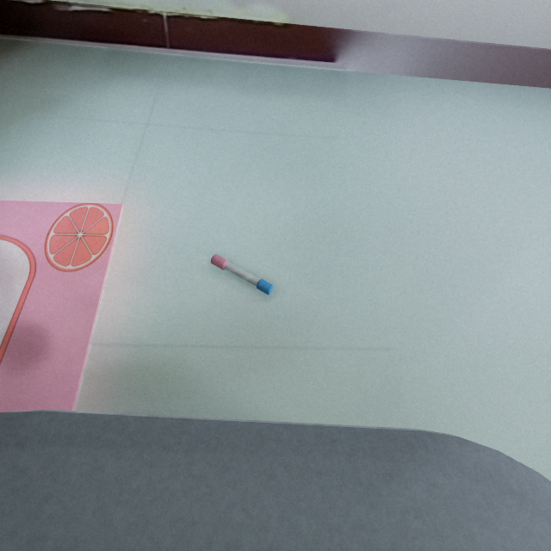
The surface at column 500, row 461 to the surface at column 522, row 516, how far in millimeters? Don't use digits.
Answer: Thirty-seven millimetres
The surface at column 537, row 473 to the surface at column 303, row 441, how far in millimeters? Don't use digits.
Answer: One hundred seventy-two millimetres
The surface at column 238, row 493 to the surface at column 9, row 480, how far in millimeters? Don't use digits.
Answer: One hundred thirty-six millimetres
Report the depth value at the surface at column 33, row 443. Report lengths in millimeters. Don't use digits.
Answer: Two hundred forty-one millimetres
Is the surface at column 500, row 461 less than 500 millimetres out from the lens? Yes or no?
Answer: Yes
